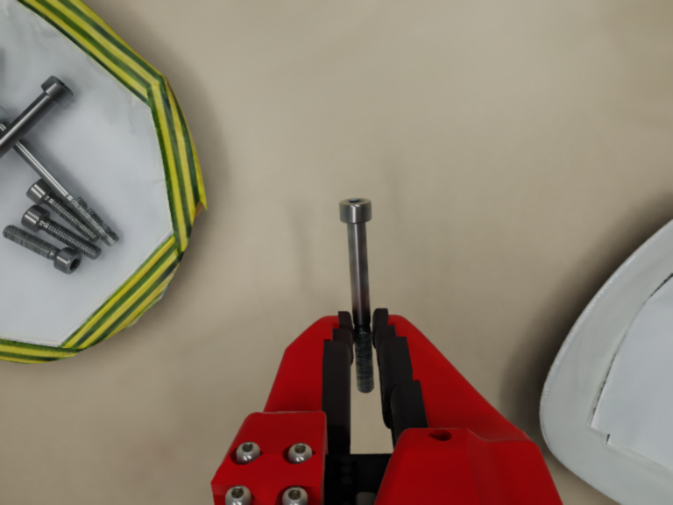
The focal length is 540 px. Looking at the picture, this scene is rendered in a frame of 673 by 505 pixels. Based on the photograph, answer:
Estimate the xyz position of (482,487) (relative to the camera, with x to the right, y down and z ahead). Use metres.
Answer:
(0.026, 0.042, 0.097)

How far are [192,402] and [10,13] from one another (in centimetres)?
17.4

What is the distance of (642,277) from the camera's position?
0.22 m

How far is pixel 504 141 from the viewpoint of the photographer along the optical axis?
22.5 cm

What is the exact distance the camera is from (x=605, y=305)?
0.22 meters

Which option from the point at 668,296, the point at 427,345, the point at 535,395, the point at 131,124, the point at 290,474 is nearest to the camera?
the point at 290,474

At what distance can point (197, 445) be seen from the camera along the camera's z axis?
0.26 metres

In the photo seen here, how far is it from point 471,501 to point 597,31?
7.63 inches

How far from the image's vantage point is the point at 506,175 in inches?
8.99

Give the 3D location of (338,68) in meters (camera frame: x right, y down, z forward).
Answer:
(0.001, -0.073, 0.216)

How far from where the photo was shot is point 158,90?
0.19 meters

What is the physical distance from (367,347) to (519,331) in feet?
0.33

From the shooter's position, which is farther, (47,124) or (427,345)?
(47,124)

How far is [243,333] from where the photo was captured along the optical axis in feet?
0.81

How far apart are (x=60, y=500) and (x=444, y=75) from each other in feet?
0.89

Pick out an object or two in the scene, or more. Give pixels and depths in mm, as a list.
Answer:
- long grey bolt (351, 210): 163 mm
- short grey bolt (39, 194): 212 mm

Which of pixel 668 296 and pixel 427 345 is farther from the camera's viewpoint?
pixel 668 296

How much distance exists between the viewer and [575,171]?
0.748 feet
